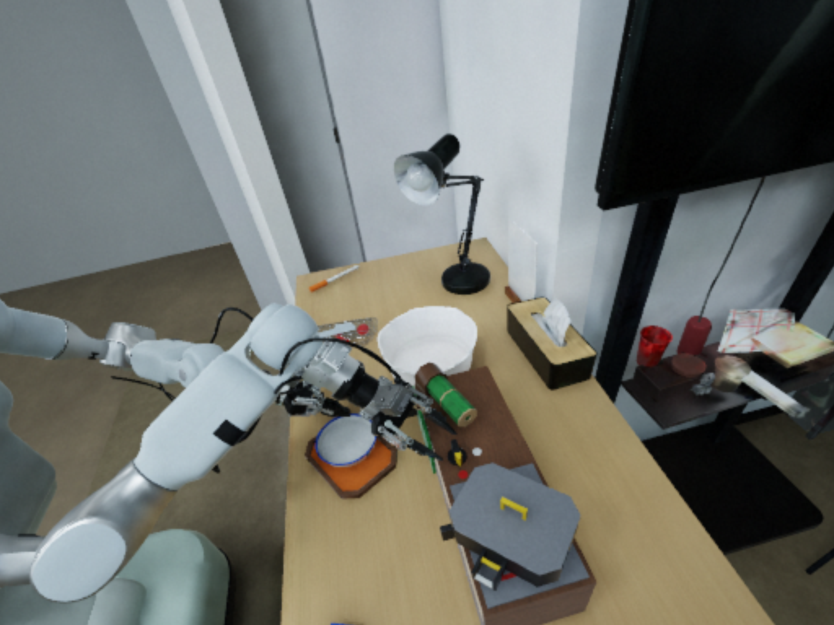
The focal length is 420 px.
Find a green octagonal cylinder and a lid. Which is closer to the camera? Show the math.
Green octagonal cylinder: pixel (460, 406), depth ≈ 72.7 cm
Lid: pixel (549, 523), depth ≈ 55.5 cm
Compare the depths: 55.5 < 72.7
Answer: lid
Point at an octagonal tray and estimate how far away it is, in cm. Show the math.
Pixel: (380, 464)
Endpoints: (314, 467), (395, 467)
Size in pixels = 395 - 314 = 81 px
Physical size ≈ 16.1 cm
Distance from the camera = focal length × physical size / size in pixels = 420 × 16.1 / 81 = 83.5 cm
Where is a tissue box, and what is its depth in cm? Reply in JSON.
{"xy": [525, 319], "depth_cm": 99.2}
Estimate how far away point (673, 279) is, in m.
1.10
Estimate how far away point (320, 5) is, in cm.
129.4
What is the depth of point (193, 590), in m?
1.18
